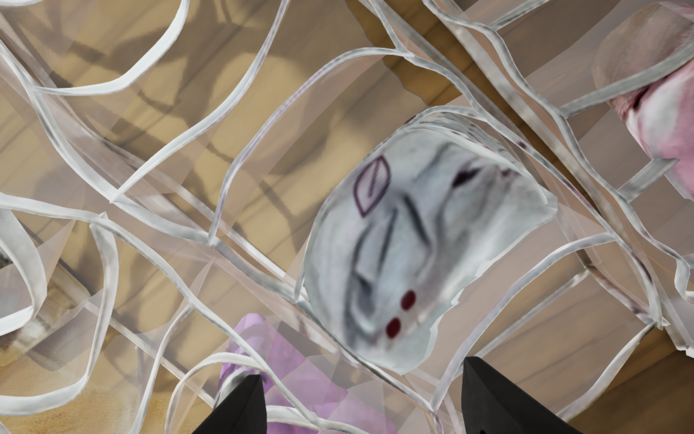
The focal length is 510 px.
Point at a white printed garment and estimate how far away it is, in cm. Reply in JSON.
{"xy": [390, 285], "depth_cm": 14.0}
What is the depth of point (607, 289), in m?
0.202
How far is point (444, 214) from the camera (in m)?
0.131
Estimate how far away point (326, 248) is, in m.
0.139
